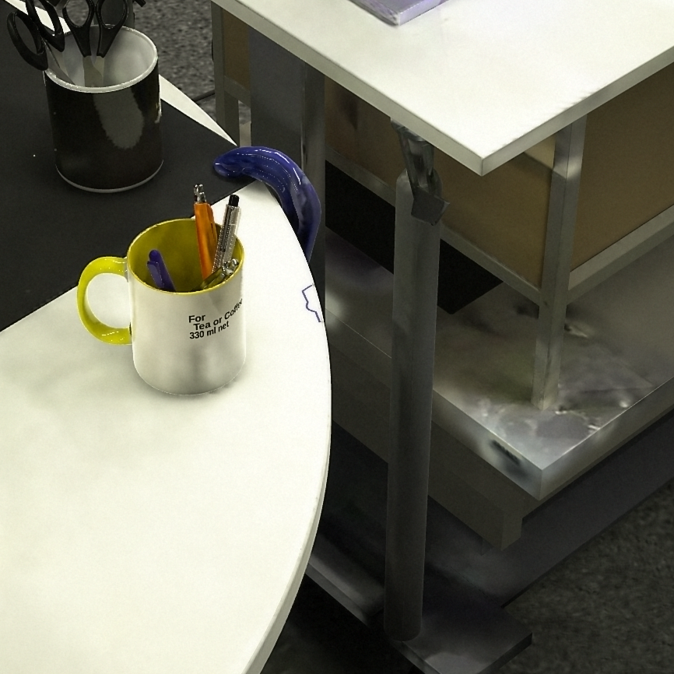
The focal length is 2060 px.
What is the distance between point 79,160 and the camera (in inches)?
63.01

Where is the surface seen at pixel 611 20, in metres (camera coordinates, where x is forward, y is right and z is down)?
(1.765, 0.235, -0.271)

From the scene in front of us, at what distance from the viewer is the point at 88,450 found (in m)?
1.42

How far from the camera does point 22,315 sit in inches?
59.61

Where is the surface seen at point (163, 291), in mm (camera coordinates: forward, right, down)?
(1388, -117, -31)

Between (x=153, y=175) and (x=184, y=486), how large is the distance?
0.34m

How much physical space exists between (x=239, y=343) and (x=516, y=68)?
41.0 centimetres

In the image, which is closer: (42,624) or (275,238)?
(42,624)

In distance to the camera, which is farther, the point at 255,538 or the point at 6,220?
the point at 6,220

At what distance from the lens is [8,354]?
1486 mm

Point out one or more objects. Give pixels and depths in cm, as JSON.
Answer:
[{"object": "clear pen", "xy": [229, 210], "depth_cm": 141.8}, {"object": "scissors", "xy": [84, 41], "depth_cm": 160.1}, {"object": "orange pen", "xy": [202, 217], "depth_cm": 143.1}, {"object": "blue pen", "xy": [164, 285], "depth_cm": 139.1}]

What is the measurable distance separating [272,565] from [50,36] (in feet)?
1.58

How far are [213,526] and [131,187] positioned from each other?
364 millimetres

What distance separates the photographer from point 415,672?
2.16 meters

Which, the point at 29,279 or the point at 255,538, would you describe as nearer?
the point at 255,538

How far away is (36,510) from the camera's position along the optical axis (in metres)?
1.37

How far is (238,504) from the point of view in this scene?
4.518ft

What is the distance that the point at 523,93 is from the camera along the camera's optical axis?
1.69m
